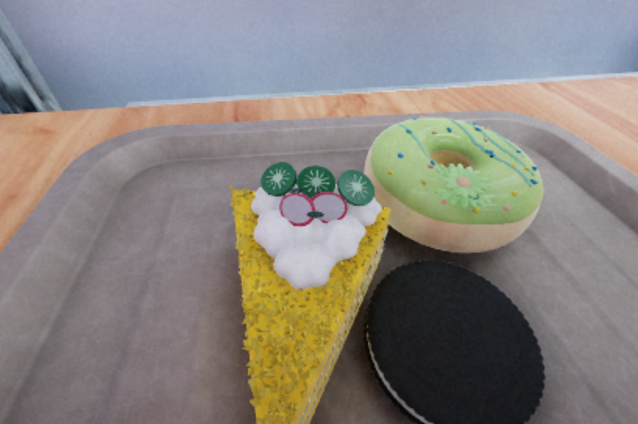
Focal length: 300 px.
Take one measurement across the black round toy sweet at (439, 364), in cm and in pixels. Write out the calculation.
Actual size ≈ 4.6 cm
Edges: (397, 407), (508, 296)
Size in the image = sqrt((508 - 397)^2 + (407 - 296)^2) = 157 px
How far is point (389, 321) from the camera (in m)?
0.083
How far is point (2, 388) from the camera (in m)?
0.076
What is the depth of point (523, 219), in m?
0.100
